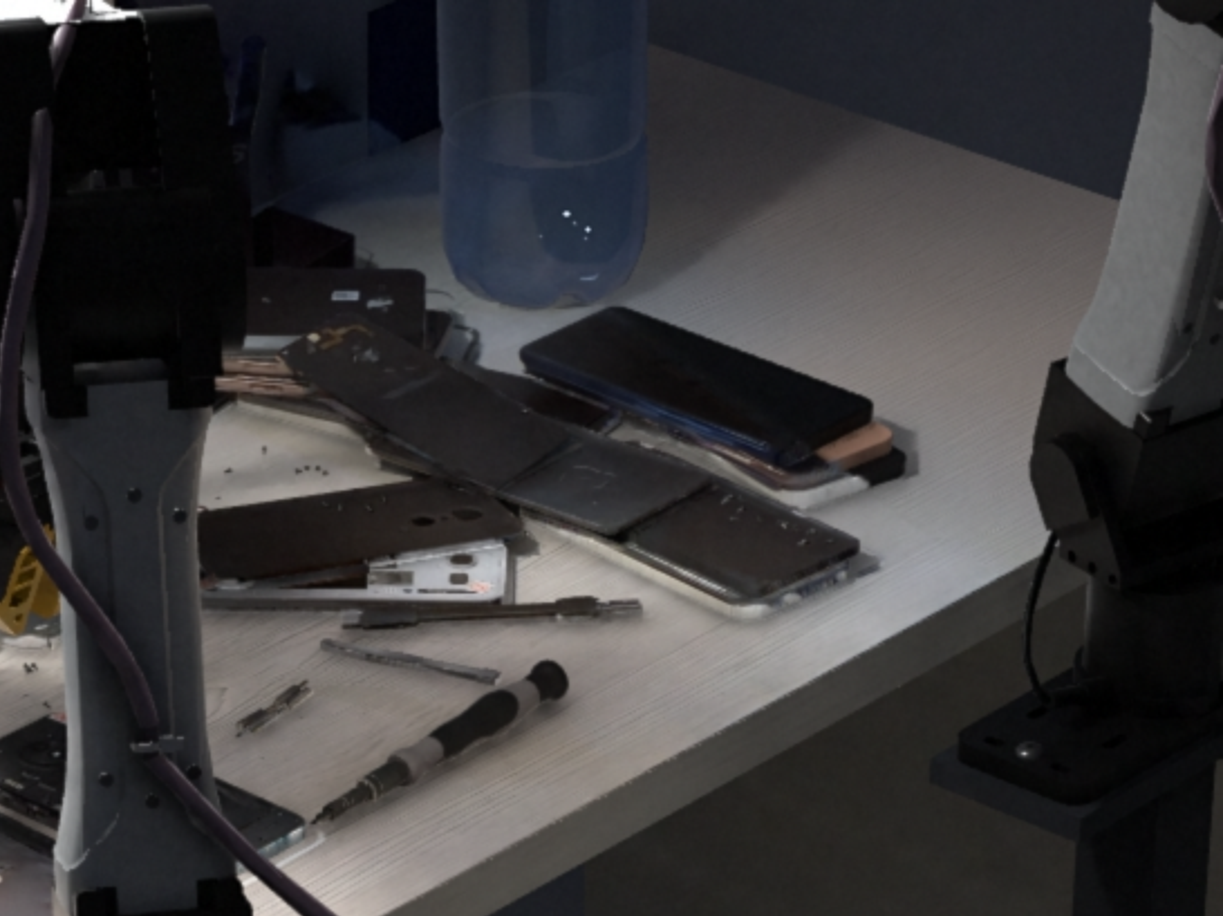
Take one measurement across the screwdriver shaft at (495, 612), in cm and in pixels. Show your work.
Physical size ≈ 13.5 cm
Edge pixels: (340, 619), (642, 606)
Size in the image = √((642 − 340)² + (619 − 606)²) = 302 px
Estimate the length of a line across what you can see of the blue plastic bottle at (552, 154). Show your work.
Physical size ≈ 10.1 cm
Edge pixels: (439, 154), (647, 154)
Size in the image = 647 − 439 = 208 px
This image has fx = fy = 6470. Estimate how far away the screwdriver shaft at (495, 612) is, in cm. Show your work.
Distance from the camera = focal length × physical size ÷ size in the image = 6470 × 13.5 ÷ 302 = 289.2 cm
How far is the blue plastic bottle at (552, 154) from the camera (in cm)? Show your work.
Distance from the camera = focal length × physical size ÷ size in the image = 6470 × 10.1 ÷ 208 = 314.2 cm
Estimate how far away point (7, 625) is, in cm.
263.8
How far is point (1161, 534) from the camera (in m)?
2.773
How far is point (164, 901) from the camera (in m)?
2.343
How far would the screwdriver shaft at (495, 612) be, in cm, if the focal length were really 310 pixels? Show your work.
Distance from the camera = focal length × physical size ÷ size in the image = 310 × 13.5 ÷ 302 = 13.9 cm
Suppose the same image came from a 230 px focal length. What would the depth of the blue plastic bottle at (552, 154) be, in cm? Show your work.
Distance from the camera = focal length × physical size ÷ size in the image = 230 × 10.1 ÷ 208 = 11.2 cm
